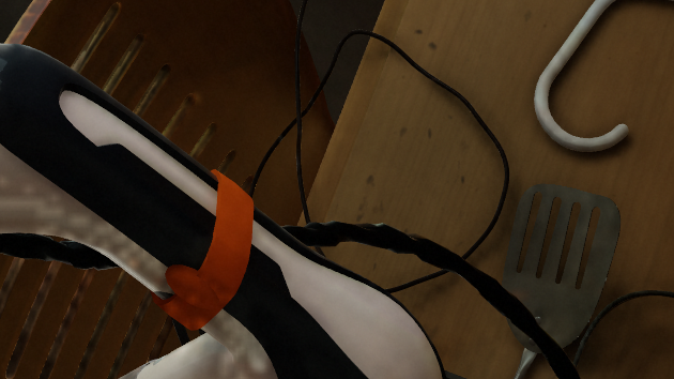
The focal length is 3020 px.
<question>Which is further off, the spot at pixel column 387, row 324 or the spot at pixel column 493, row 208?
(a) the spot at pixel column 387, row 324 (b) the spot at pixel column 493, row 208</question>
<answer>(b) the spot at pixel column 493, row 208</answer>
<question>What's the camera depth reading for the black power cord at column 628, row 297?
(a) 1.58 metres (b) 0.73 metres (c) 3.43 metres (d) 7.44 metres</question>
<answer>(a) 1.58 metres</answer>
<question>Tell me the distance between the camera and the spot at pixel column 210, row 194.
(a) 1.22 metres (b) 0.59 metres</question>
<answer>(a) 1.22 metres</answer>
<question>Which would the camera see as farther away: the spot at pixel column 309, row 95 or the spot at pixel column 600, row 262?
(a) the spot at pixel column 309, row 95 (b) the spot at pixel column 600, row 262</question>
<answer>(a) the spot at pixel column 309, row 95</answer>
